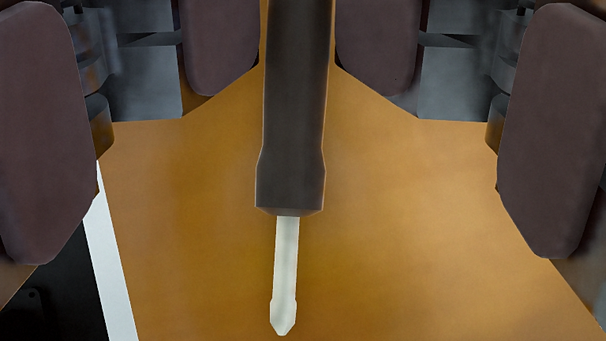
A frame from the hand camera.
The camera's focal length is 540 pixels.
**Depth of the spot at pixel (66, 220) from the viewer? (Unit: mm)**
about 72 millimeters

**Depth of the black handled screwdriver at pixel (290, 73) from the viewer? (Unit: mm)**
about 135 millimeters

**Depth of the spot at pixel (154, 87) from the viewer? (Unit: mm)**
about 107 millimeters

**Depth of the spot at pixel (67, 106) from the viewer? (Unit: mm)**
about 71 millimeters

